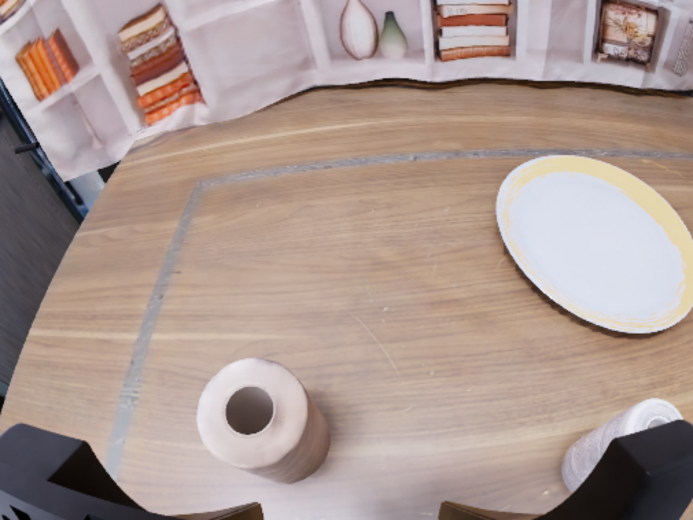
the white plate at pixel <557, 233> / the tan roll at pixel <246, 399> distance: 0.346 m.
distance camera to the tan roll at pixel <246, 399>: 0.228 m.
the white plate at pixel <557, 233> depth from viewpoint: 0.365 m.
pixel <190, 490> z distance from camera: 0.248 m.
